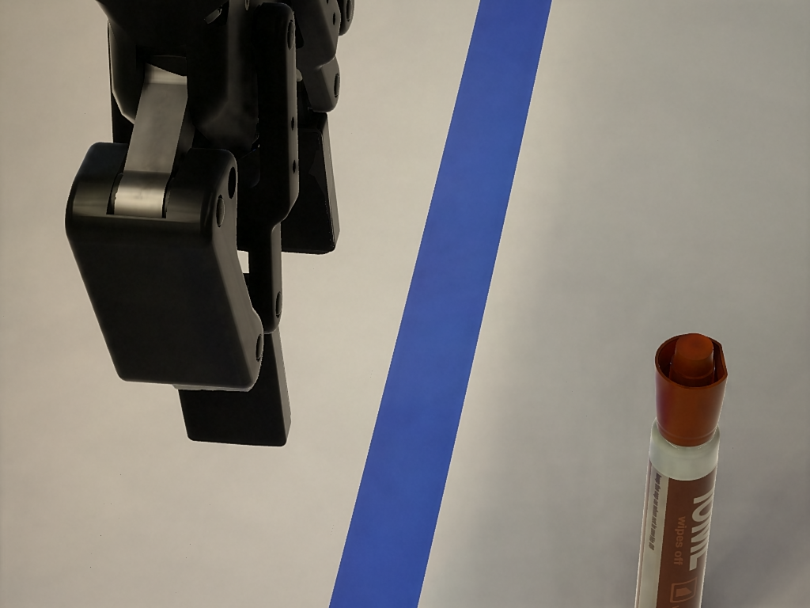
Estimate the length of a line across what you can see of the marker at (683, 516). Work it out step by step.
Real size ≈ 1.7 cm
Edge pixels: (643, 512), (711, 519)
Size in pixels = √((711 − 643)² + (519 − 512)²) = 68 px
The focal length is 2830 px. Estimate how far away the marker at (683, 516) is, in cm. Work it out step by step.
Distance from the camera = focal length × real size / size in pixels = 2830 × 1.7 / 68 = 70.8 cm
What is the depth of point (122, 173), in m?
0.513
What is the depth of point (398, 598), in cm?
78.3
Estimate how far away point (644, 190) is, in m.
0.898
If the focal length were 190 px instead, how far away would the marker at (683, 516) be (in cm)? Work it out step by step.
Distance from the camera = focal length × real size / size in pixels = 190 × 1.7 / 68 = 4.8 cm
